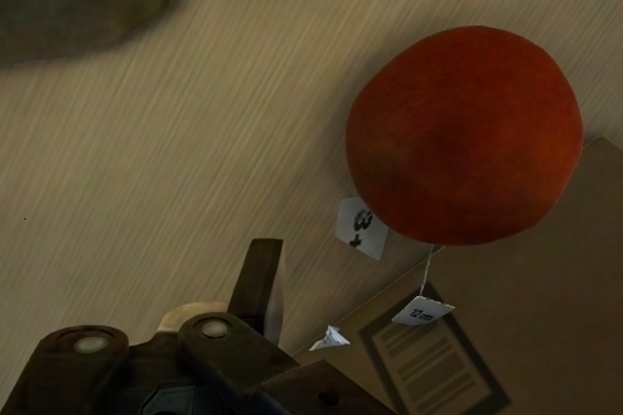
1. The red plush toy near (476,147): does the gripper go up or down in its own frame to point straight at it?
Up.
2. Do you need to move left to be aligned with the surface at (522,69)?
No.
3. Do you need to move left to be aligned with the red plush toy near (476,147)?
No.
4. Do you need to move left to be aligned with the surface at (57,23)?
Yes.
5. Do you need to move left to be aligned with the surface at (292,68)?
Yes.
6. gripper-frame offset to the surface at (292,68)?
48 mm left / 30 mm up / 95 mm forward.
